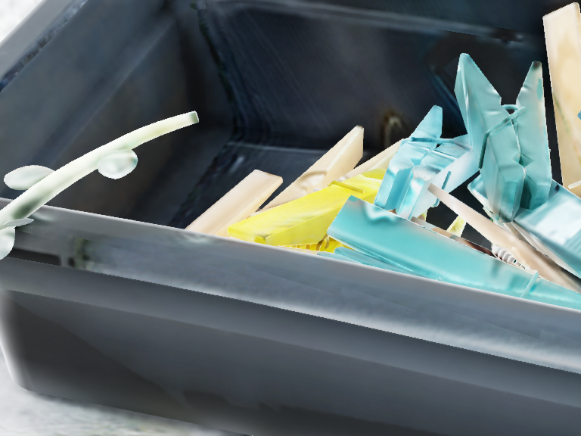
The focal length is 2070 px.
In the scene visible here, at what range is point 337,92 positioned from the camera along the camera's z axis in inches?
21.59

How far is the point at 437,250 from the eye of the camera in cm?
45.7

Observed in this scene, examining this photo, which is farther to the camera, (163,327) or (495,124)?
(495,124)

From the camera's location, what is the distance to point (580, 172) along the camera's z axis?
1.625ft

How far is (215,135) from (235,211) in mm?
60

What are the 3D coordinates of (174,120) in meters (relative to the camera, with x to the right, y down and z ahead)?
(-0.022, -0.019, 0.400)

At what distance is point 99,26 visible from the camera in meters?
0.510

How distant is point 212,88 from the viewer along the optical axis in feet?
1.833

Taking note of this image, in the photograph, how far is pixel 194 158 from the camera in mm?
549

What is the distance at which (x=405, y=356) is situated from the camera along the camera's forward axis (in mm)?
412

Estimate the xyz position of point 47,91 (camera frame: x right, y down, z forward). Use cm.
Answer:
(-5.7, -3.0, 48.5)

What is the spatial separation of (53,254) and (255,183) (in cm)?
10.8

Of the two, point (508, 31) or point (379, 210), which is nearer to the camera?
point (379, 210)

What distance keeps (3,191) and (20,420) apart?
0.171 feet

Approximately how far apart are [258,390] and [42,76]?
0.318ft

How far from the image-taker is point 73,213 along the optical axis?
16.38 inches
